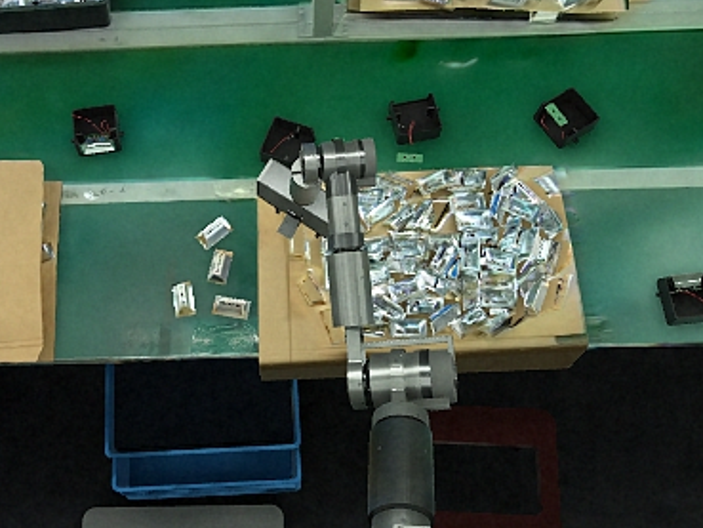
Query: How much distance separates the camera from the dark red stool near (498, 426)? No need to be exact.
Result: Maybe 1.8 m.
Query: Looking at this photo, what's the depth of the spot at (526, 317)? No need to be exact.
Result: Roughly 1.6 m.
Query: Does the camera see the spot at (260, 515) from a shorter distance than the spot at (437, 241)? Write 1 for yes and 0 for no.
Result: 0
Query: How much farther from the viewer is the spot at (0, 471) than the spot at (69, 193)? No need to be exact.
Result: by 0.5 m
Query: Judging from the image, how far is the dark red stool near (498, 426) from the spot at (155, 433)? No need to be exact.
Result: 0.7 m
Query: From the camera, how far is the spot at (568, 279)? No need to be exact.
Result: The spot at (568, 279) sits about 1.6 m away.
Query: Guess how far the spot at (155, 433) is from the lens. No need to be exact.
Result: 1.9 m, roughly.
